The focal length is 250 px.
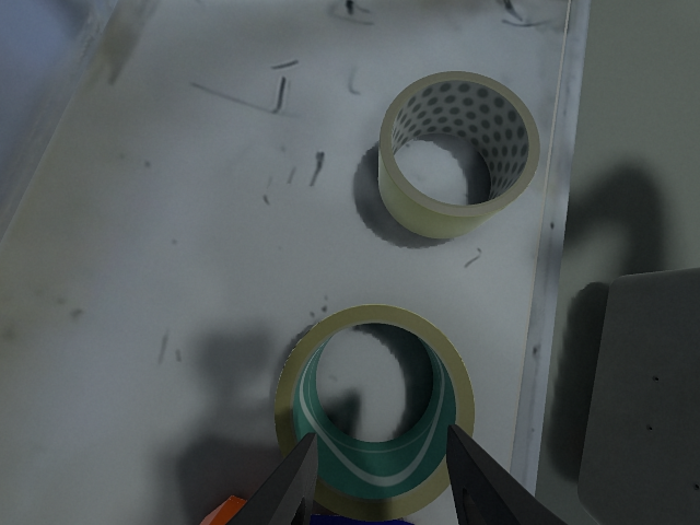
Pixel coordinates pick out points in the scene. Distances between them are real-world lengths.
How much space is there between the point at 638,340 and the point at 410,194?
1.986ft

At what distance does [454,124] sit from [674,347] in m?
0.546

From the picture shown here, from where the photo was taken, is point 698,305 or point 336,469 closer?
point 336,469

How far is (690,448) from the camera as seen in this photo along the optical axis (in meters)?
0.295

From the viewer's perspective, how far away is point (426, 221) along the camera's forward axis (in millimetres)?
142

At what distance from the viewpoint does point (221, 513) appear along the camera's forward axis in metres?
0.146

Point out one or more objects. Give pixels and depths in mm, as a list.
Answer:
- pale yellow tape roll (483, 109): 146 mm

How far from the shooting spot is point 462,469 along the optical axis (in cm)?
6.3

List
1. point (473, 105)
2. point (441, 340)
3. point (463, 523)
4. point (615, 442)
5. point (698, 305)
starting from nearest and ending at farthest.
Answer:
point (463, 523) < point (441, 340) < point (473, 105) < point (698, 305) < point (615, 442)

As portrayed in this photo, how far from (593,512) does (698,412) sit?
27.0 centimetres

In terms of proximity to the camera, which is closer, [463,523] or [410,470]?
[463,523]

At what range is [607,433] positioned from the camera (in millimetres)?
409

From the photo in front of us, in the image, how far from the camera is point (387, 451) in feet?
0.468

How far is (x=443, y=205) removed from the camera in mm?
126

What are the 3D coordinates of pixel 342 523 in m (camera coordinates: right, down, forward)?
(0.000, 0.146, 0.142)

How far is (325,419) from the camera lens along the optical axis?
156 mm

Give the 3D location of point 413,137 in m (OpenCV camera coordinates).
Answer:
(0.053, -0.095, 0.181)
